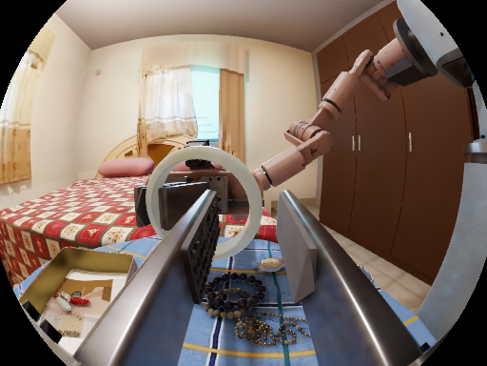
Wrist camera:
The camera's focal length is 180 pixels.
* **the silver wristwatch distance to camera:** 29.0 cm
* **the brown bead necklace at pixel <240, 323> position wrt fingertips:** 0.7 cm left, 16.5 cm down, 3.0 cm forward
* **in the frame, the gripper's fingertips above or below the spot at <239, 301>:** above
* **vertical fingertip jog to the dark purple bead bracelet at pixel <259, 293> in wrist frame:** 16.1 cm down
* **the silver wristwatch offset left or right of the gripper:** 3.8 cm right
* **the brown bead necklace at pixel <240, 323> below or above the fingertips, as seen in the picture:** below
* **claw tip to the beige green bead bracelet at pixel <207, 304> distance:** 18.3 cm
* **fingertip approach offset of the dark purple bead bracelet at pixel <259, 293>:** 7.8 cm
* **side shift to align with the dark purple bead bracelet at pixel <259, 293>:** 1.8 cm right
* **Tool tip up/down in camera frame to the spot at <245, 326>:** down
